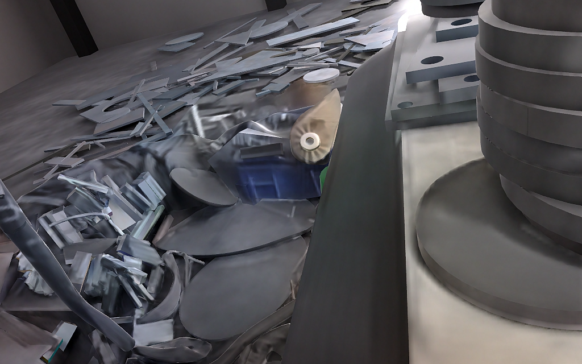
- Please identify which of pixel [127, 212] and pixel [516, 92] is nearest the camera.
- It's pixel [516, 92].
- Please identify which of pixel [393, 328] and pixel [355, 114] is nearest the camera.
- It's pixel [393, 328].
- Please identify which of pixel [547, 172] and pixel [324, 134] is nearest the camera.
- It's pixel [547, 172].
- What distance is pixel [344, 275] from the camera at? In mm, please.
- Estimated at 187 mm.
- Measure how far pixel [344, 275] and pixel [355, 114] are from each other. In mm, please.
- Best guess: 173 mm.
- how far apart pixel [516, 92] and pixel [393, 328]
In mm, please.
- About 88 mm, straight-line.
